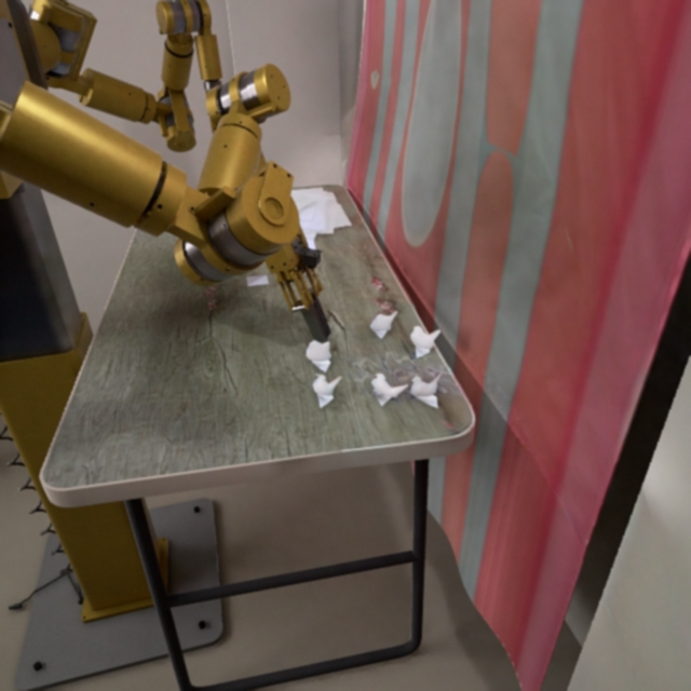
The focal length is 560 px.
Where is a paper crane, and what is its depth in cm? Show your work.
Pixel: (382, 396)
Edge pixels: (376, 377), (396, 397)
Span in the image = √((396 − 376)² + (397 − 377)²) = 28 px
Real span ≈ 4.2 cm
Depth = focal length × real span / span in the image = 560 × 4.2 / 28 = 84.0 cm
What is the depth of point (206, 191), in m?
0.68
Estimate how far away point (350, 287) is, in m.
1.16
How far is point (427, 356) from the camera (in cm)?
93.9
